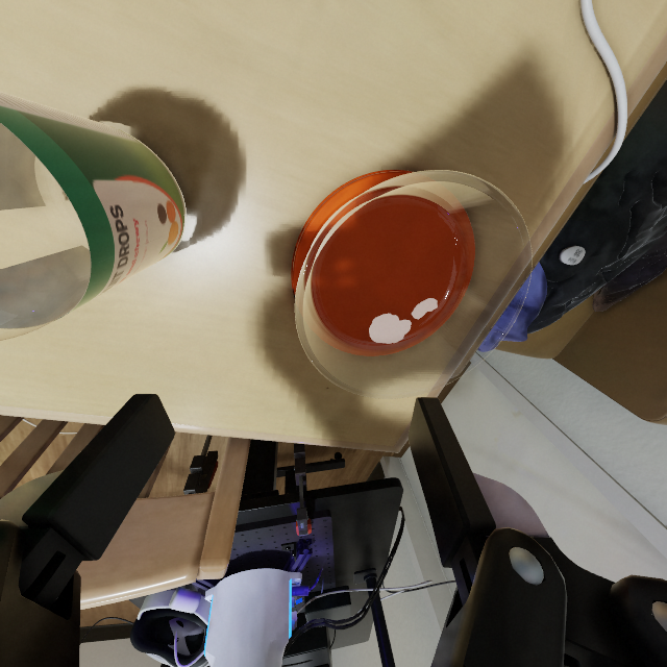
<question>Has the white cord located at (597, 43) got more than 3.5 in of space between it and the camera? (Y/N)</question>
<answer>Y</answer>
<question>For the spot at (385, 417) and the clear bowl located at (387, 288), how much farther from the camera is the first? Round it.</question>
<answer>~4 in</answer>
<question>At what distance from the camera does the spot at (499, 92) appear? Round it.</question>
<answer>~7 in</answer>
